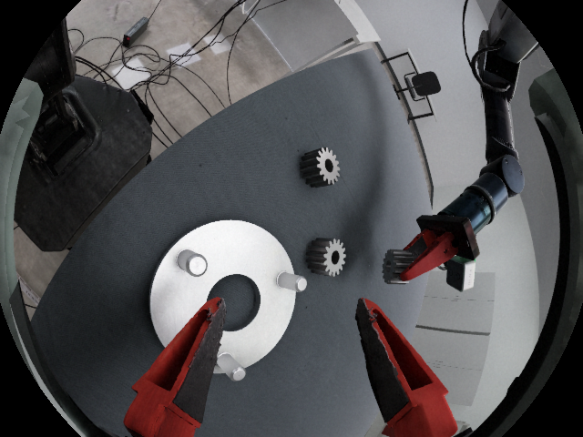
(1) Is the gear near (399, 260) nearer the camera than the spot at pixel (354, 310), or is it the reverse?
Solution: The gear near (399, 260), by the look of it.
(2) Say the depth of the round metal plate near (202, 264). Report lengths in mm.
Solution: Close to 117 millimetres.
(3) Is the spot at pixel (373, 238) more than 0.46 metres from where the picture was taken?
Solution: no
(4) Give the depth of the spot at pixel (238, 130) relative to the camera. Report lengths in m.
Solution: Depth: 0.173 metres.
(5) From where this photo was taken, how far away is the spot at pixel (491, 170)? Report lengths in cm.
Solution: That's 20.4 centimetres.
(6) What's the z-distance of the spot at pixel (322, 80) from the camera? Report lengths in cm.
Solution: Estimated at 26.8 centimetres.
